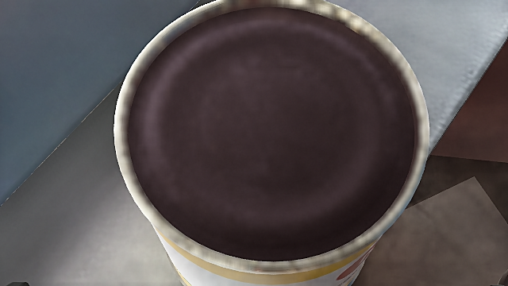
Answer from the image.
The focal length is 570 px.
Operator question: is point (78, 104) on the right of the gripper?
No

What lateral offset do the fingertips have to make up to be aligned with point (362, 48)?
My estimate is 0.026 meters right.

How far must the jaws travel forward to reach the level of point (78, 104)?
Looks like 0.081 meters.

aligned with point (340, 157) within 0.013 meters?
No

How far forward must the end effector still travel before its fingertips draw even with point (340, 157)?
Looks like 0.033 meters.

